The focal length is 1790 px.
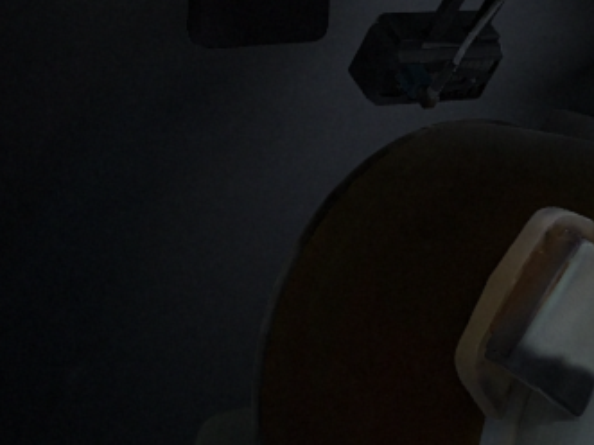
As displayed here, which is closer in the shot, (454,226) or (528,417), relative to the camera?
(528,417)

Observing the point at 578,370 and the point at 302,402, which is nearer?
the point at 578,370

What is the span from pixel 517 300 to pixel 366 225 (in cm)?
15.2

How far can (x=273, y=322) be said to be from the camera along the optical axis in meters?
0.936

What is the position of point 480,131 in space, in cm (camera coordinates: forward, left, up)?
(96.5, -9.9, 4.9)

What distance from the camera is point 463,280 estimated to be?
84.8cm

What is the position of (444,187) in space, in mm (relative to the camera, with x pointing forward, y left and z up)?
(906, -74, 18)

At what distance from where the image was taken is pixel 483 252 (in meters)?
0.852

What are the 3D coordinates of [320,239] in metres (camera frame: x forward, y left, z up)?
(0.934, -0.012, -0.009)

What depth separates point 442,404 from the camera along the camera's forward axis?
2.724 feet

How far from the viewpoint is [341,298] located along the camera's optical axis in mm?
901

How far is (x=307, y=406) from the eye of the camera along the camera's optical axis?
2.979 feet

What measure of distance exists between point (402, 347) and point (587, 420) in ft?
0.373

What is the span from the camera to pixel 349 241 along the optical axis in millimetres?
918

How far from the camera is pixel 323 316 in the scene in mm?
906

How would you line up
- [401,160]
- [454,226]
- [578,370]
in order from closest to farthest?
[578,370], [454,226], [401,160]

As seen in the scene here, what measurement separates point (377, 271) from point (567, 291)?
0.141 metres

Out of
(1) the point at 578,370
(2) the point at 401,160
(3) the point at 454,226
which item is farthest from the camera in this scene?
(2) the point at 401,160

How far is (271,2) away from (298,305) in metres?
0.156

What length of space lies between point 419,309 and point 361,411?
0.059 meters

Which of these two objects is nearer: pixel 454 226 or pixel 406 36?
pixel 406 36

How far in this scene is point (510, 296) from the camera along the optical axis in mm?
786

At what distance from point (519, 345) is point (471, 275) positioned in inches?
3.35
